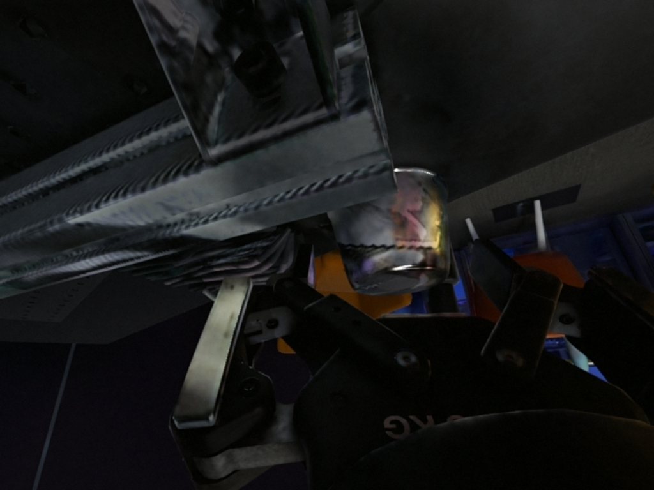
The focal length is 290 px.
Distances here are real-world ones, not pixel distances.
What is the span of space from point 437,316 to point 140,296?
0.381 metres

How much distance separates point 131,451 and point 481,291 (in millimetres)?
1729

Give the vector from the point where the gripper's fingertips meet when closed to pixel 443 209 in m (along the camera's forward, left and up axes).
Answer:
(-0.005, -0.031, 0.021)

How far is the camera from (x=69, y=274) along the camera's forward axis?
14.2 centimetres

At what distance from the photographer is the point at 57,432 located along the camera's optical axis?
82.0cm

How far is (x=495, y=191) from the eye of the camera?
1.607 meters

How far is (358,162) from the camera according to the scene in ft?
0.304

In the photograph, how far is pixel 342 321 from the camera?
0.088 m

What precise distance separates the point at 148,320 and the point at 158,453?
829 millimetres

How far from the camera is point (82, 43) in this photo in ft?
0.274

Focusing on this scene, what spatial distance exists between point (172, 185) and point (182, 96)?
0.025 m

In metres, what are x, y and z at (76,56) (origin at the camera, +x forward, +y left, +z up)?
(0.087, 0.075, 0.056)

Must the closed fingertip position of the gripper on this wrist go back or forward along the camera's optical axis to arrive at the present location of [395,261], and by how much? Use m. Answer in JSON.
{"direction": "back", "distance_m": 0.023}

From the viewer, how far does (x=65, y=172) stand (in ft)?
0.364

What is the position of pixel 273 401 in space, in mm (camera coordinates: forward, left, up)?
(75, 14, -40)

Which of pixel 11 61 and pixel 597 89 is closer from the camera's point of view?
pixel 11 61

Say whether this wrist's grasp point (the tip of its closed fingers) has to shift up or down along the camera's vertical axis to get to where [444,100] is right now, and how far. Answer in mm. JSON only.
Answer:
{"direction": "up", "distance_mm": 62}

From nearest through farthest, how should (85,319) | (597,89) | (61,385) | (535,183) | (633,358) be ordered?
(633,358) → (597,89) → (85,319) → (61,385) → (535,183)

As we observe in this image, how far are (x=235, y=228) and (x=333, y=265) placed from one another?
1.157 metres

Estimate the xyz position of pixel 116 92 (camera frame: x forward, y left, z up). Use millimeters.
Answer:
(98, 71, 51)

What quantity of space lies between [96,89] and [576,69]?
176 mm

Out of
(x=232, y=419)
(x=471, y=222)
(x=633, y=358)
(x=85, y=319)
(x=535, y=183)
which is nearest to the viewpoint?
(x=232, y=419)

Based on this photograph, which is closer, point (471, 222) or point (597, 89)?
point (597, 89)

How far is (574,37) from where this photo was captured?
103mm

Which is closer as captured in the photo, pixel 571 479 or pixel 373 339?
pixel 571 479

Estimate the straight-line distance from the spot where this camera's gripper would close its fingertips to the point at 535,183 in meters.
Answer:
1.780

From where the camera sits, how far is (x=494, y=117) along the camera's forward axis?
0.439ft
